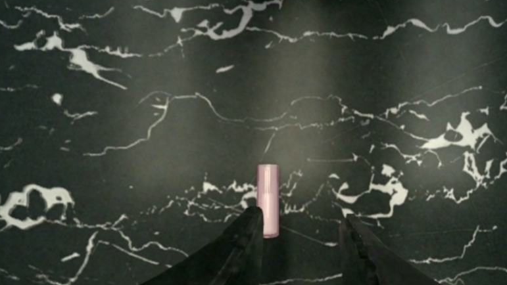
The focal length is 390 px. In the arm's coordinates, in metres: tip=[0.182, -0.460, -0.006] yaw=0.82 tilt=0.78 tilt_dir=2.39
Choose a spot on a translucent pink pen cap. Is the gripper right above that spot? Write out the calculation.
Translucent pink pen cap: pixel (270, 184)
Going straight down, the gripper lands at: (304, 176)
Gap right in the image ≈ -0.018 m
Gap up in the image ≈ -0.003 m
Image right, in the arm's axes = (cos(yaw), sin(yaw)) = (cos(0.82), sin(0.82)) = (0.682, 0.731)
Image up, in the arm's axes = (-sin(yaw), cos(yaw)) = (-0.731, 0.682)
Move = gap right × image right + gap up × image up = -0.018 × (0.682, 0.731) + (-0.003) × (-0.731, 0.682) = (-0.010, -0.015) m
New position = tip + move = (0.182, -0.460) + (-0.010, -0.015) = (0.172, -0.475) m
Distance to move = √((-0.010)² + (-0.015)²) = 0.018 m
Lined up (within 0.02 m)? 0.018 < 0.02, so yes
